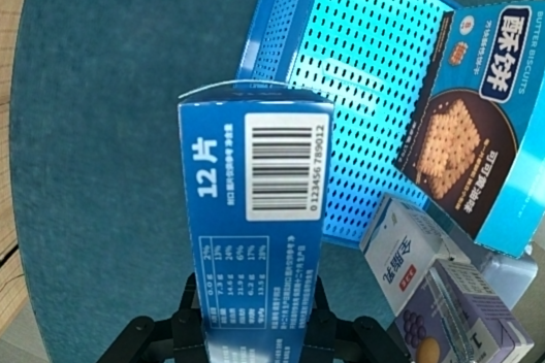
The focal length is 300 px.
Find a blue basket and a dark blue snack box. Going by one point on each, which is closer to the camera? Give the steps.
Blue basket: pixel (309, 3), depth ≈ 21.0 cm
Dark blue snack box: pixel (269, 191), depth ≈ 9.8 cm
Comparison: 9.8 < 21.0
Answer: dark blue snack box
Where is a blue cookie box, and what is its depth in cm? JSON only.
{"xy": [508, 121], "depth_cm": 13.0}
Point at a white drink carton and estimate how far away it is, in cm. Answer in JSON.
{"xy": [399, 259], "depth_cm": 22.3}
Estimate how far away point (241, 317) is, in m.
0.123
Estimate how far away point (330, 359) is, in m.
0.095
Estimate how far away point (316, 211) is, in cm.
10.2
